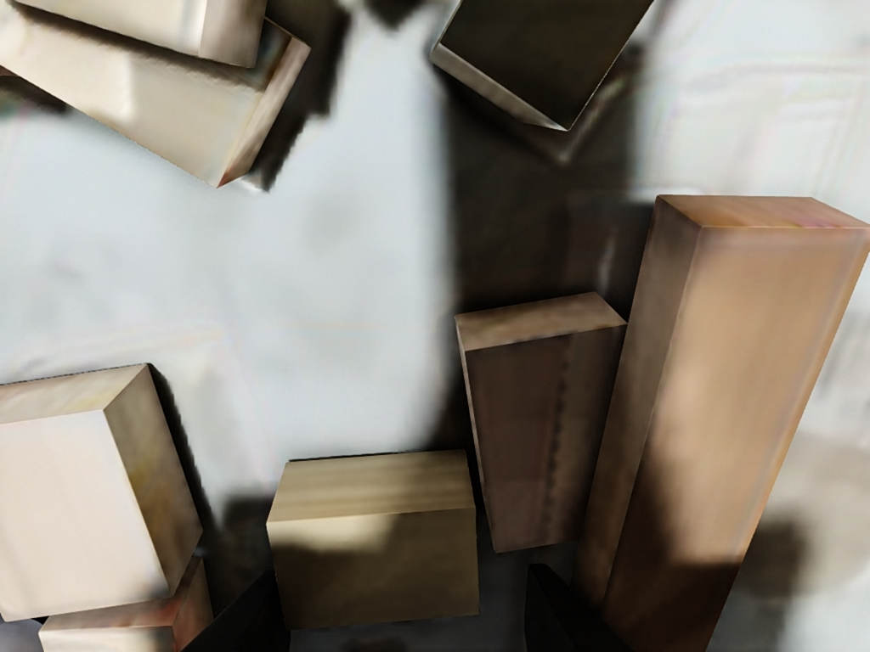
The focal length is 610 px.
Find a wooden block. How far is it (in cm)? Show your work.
Position in the image: (361, 520)
Edges: (270, 547), (476, 530)
Size in the image = sqrt((476 - 270)**2 + (547 - 530)**2) = 207 px
Actual size ~ 3.0 cm
Distance = focal length * actual size / size in the image = 610 * 3.0 / 207 = 8.8 cm
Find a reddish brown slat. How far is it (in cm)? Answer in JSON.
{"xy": [684, 460], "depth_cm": 7.1}
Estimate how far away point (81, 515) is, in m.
0.09
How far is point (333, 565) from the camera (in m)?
0.09
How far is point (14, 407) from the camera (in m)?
0.08
